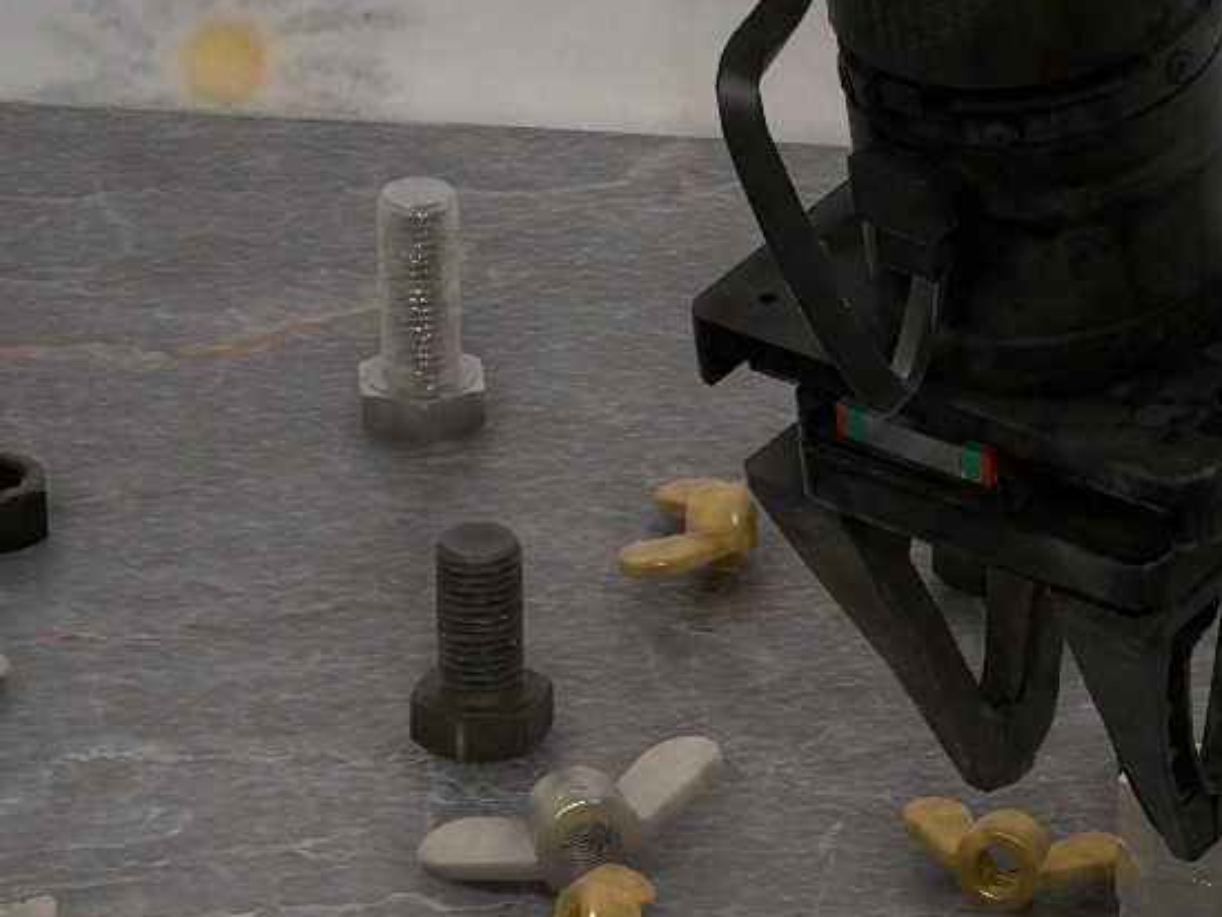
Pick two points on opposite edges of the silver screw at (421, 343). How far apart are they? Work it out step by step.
Actual size ≈ 5.2 cm
Endpoints: (421, 178), (421, 442)
Size in the image = 442 − 178 = 264 px
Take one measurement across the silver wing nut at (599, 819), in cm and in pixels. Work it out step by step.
Actual size ≈ 5.1 cm
Endpoints: (420, 867), (698, 794)
Size in the image = √((698 − 420)² + (867 − 794)²) = 287 px
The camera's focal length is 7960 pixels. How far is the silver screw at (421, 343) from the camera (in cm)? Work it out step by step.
Distance from the camera = focal length × actual size ÷ size in the image = 7960 × 5.2 ÷ 264 = 156.8 cm
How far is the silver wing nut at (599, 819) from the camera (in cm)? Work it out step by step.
Distance from the camera = focal length × actual size ÷ size in the image = 7960 × 5.1 ÷ 287 = 141.4 cm
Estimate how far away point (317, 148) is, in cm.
168.5
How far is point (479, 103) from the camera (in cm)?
173.6
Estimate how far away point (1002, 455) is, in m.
1.245
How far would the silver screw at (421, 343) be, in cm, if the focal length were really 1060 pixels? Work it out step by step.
Distance from the camera = focal length × actual size ÷ size in the image = 1060 × 5.2 ÷ 264 = 20.9 cm
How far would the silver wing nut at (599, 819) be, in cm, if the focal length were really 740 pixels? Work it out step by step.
Distance from the camera = focal length × actual size ÷ size in the image = 740 × 5.1 ÷ 287 = 13.1 cm
